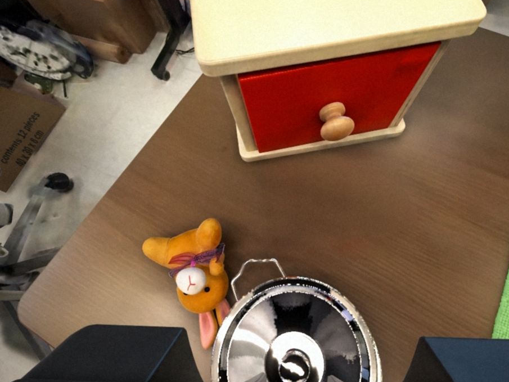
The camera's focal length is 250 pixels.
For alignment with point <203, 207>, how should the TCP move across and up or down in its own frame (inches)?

3.2 inches to the left, 2.6 inches up

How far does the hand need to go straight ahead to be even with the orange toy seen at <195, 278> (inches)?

about 1.5 inches

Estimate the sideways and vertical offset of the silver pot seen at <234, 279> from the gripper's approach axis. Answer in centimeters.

4.3 centimeters to the left, 3.2 centimeters up

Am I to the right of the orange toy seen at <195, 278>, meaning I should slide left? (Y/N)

Y

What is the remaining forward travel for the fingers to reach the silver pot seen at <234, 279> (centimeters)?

about 4.5 centimeters

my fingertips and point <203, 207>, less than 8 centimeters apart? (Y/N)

N

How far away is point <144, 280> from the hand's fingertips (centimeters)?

about 13.8 centimeters

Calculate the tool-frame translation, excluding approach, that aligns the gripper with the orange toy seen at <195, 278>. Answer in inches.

2.6 inches to the left, 1.4 inches up

